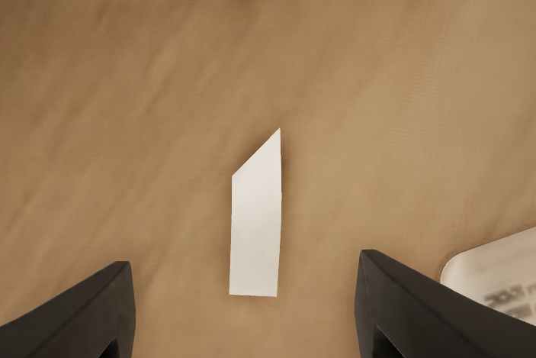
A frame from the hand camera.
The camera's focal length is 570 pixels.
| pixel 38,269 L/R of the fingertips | left |
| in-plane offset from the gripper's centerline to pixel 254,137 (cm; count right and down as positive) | [0.3, -1.2] |
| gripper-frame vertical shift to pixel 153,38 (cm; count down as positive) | -3.3 |
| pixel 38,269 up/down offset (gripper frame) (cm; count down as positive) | 1.6 |
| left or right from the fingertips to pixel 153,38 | left |
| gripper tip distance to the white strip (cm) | 2.9 |
